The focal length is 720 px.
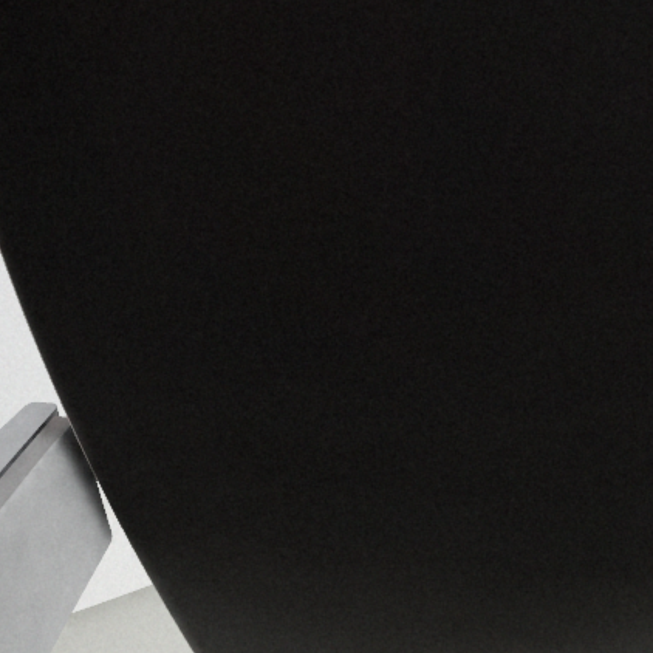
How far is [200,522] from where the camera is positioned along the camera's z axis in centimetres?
7.4

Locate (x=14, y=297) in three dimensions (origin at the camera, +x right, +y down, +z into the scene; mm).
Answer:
(-101, -8, 219)

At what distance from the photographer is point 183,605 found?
0.088 m

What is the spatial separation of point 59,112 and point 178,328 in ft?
0.064

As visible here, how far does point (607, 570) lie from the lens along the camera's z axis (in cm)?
7.2

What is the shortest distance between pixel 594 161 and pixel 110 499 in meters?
0.059

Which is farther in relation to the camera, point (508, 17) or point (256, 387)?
point (256, 387)

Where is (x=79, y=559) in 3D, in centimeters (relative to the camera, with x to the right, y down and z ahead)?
(-2.8, 2.6, 7.5)

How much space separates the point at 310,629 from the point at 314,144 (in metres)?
0.065

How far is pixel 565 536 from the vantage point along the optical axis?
0.224ft

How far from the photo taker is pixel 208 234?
5.1 centimetres

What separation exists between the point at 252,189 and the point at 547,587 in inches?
2.18

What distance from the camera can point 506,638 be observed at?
0.274 feet

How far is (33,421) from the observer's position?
7.4cm

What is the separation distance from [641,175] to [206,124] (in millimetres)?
29

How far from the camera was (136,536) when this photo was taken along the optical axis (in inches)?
3.09

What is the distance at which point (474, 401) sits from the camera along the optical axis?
0.058m

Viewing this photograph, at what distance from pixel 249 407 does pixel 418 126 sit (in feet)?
0.096

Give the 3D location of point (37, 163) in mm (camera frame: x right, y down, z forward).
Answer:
(-22, -12, 49)
